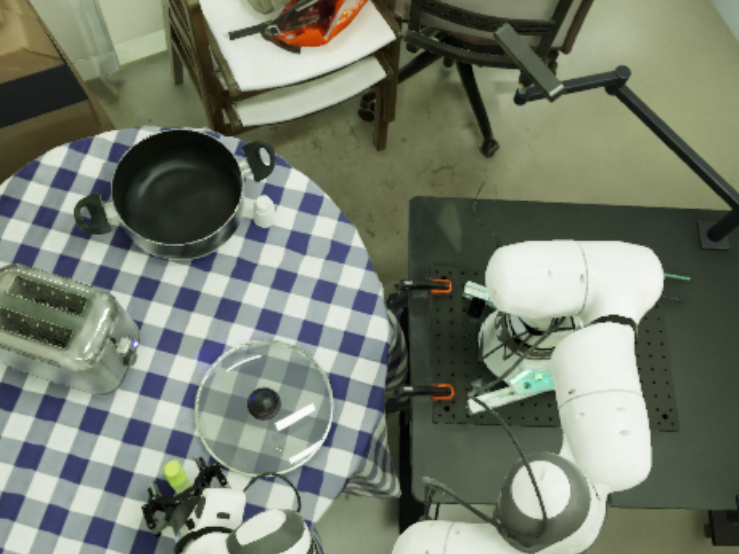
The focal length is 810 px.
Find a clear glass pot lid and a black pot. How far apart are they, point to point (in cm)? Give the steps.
Clear glass pot lid: pixel (277, 411), depth ≈ 142.8 cm
Black pot: pixel (180, 172), depth ≈ 163.1 cm
Difference across the image ≈ 49.2 cm
Depth difference = 163.1 - 142.8 = 20.3 cm
Straight-line distance = sqrt(difference across the image^2 + depth difference^2) = sqrt(49.2^2 + 20.3^2) = 53.2 cm
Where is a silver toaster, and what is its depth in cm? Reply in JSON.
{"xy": [55, 328], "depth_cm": 134.1}
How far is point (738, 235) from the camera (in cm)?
166.2
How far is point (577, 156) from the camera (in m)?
2.579
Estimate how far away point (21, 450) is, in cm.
140.8
